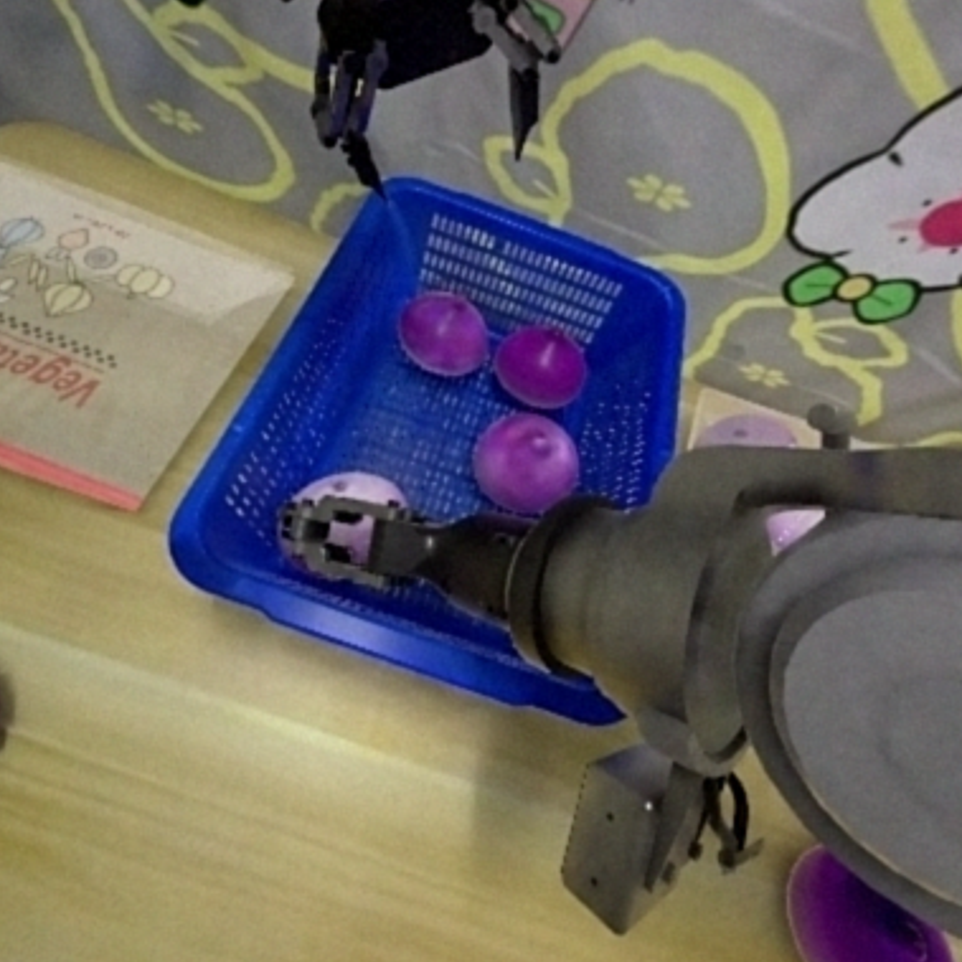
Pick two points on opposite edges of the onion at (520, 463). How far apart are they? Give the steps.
Actual size ≈ 7.9 cm
Edge pixels: (472, 463), (578, 463)
Apparent size = 578 - 472 = 106 px
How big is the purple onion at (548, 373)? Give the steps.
Actual size ≈ 7.5 cm
Edge pixels: (510, 335), (573, 398)
Apparent size = √((573 - 510)² + (398 - 335)²) = 89 px
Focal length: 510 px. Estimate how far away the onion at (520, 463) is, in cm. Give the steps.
Depth = focal length × actual size / apparent size = 510 × 7.9 / 106 = 38.0 cm
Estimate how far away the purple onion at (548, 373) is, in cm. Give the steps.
Depth = focal length × actual size / apparent size = 510 × 7.5 / 89 = 43.0 cm
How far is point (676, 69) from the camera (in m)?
0.329
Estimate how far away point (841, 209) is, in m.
0.369
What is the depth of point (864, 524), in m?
0.122
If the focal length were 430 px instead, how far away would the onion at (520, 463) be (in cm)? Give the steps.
Depth = focal length × actual size / apparent size = 430 × 7.9 / 106 = 32.0 cm
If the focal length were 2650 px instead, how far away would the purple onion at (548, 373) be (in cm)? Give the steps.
Depth = focal length × actual size / apparent size = 2650 × 7.5 / 89 = 223.3 cm
